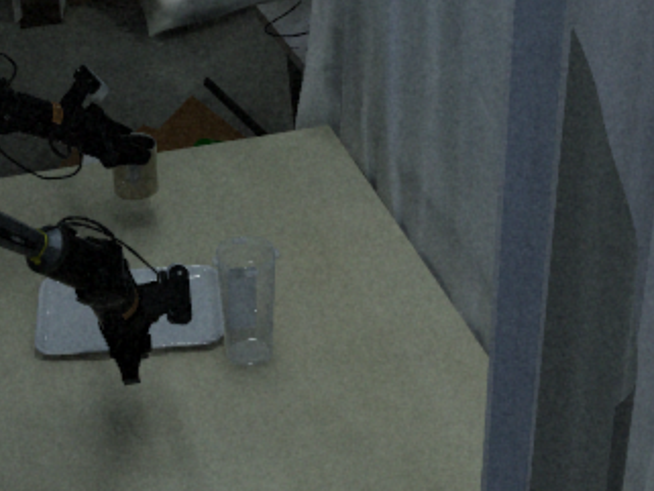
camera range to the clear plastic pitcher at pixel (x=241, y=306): 2.1 m.
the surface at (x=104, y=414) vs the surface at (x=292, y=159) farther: The surface at (x=292, y=159).
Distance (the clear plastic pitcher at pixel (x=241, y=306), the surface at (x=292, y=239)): 0.3 m.
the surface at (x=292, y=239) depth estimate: 2.4 m.
